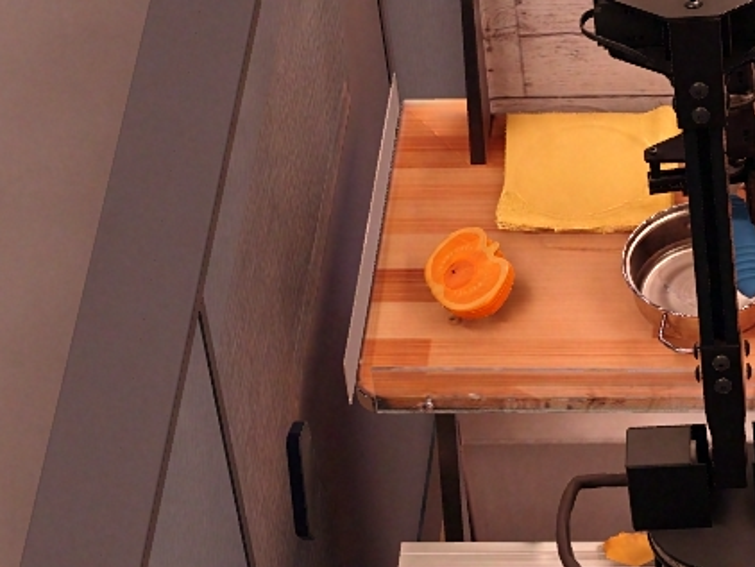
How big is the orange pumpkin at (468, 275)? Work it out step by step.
Actual span ≈ 4.9 cm
Edges: (441, 303), (499, 245)
Apparent span = √((499 - 441)² + (303 - 245)²) = 82 px
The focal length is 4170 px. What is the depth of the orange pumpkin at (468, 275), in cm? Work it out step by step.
Distance = focal length · actual span / apparent span = 4170 · 4.9 / 82 = 249.2 cm
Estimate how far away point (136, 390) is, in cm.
214.5
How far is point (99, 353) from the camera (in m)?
2.17
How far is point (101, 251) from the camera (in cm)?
222.1
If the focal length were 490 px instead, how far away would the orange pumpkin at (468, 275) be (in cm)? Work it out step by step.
Distance = focal length · actual span / apparent span = 490 · 4.9 / 82 = 29.3 cm
